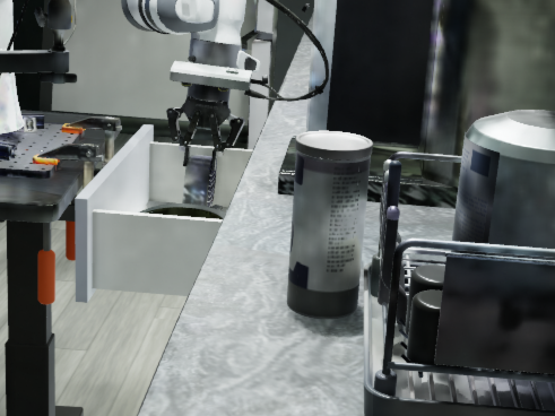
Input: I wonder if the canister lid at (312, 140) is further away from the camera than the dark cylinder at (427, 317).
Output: Yep.
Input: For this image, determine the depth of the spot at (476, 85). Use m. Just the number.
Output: 1.35
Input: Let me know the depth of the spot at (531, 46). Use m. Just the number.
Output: 1.32
